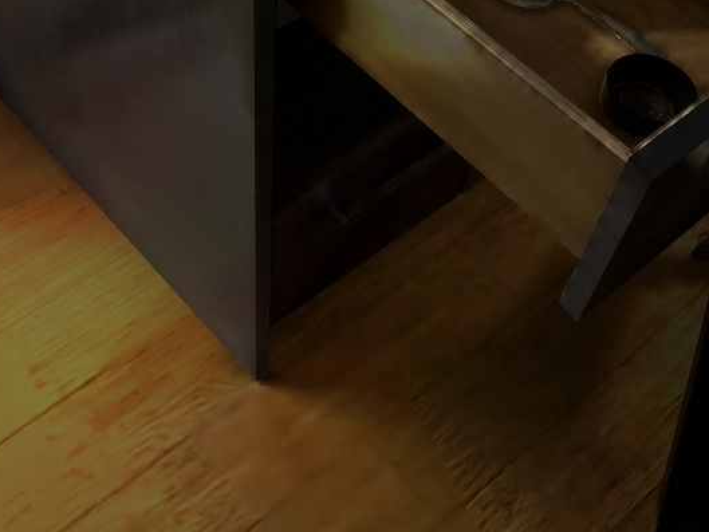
- point (x=26, y=212) observed depth: 1.397 meters
- sensor-to-point (x=245, y=10) distance: 0.780 meters
- farther from lens, point (x=77, y=46) or point (x=170, y=361): point (x=170, y=361)
- camera distance difference point (x=361, y=378) vs point (x=684, y=138): 0.701 meters
- point (x=130, y=519) depth value: 1.177 meters
- 3D distance between point (x=170, y=361) and point (x=77, y=46): 0.404 meters
- range point (x=684, y=138) to point (x=26, y=212): 1.021 meters
